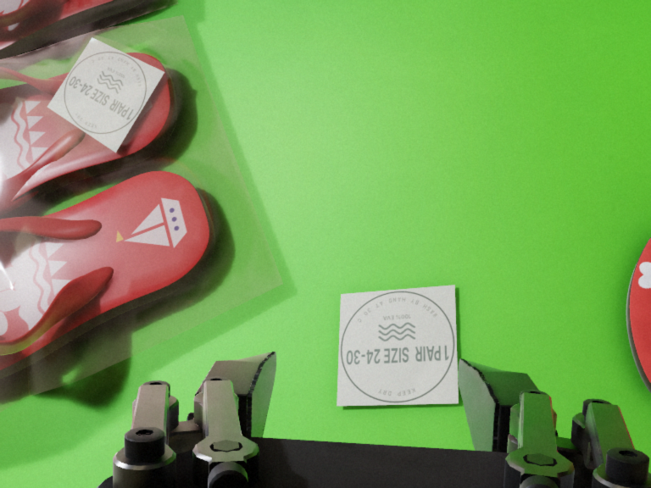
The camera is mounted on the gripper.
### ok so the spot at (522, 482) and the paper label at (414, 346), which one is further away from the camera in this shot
the paper label at (414, 346)

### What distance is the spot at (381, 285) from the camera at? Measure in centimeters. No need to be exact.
~33cm

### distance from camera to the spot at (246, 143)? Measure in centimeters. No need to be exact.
~37cm

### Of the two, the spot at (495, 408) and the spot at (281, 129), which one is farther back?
the spot at (281, 129)

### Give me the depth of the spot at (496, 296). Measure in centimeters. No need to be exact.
~32cm

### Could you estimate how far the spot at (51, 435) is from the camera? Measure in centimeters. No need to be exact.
~34cm

